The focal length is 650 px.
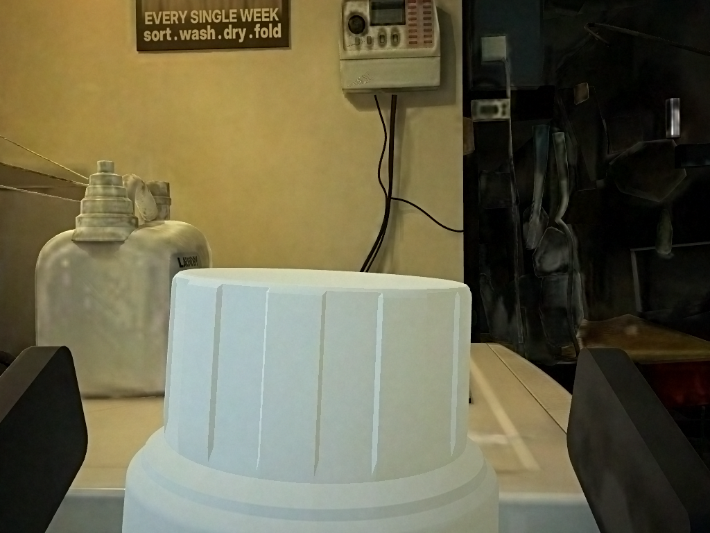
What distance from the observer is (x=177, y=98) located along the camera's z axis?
1.222m

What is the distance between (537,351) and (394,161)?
0.549 meters

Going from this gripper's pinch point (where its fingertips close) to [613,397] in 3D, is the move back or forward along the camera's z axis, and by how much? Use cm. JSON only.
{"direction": "back", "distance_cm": 2.8}

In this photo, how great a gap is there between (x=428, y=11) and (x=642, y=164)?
97.4 centimetres

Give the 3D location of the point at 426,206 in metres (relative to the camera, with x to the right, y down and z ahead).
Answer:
(0.131, -0.111, 1.205)

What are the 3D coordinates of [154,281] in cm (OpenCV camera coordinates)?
(-21.8, 1.6, 71.1)

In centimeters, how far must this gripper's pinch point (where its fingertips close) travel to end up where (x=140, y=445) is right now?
47.2

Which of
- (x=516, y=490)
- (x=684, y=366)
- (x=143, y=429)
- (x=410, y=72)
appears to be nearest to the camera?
(x=516, y=490)

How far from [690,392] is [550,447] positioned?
105.8 centimetres

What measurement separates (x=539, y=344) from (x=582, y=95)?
670 millimetres

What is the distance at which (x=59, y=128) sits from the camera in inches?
48.52

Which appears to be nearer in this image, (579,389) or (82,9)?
(579,389)

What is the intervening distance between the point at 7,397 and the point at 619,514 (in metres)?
0.085

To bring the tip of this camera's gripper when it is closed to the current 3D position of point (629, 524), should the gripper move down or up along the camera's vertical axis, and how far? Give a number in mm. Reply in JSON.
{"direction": "down", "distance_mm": 17}

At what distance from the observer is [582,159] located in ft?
5.980

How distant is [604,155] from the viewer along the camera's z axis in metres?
1.815

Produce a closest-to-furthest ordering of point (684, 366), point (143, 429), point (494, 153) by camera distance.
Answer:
point (143, 429) → point (684, 366) → point (494, 153)

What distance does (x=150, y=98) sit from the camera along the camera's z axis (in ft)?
4.017

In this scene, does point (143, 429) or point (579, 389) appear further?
point (143, 429)

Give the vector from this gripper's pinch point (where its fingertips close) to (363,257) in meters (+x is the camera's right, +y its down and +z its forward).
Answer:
(0.021, -0.034, 1.093)

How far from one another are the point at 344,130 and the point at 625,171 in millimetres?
1017

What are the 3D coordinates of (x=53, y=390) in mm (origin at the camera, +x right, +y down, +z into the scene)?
(-45, 19, 99)

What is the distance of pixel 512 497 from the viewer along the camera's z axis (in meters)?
0.416

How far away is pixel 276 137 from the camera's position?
121.5cm

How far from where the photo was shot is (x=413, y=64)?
3.843 ft

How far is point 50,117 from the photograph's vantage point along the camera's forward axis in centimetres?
123.3

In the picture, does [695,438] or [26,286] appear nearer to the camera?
[26,286]
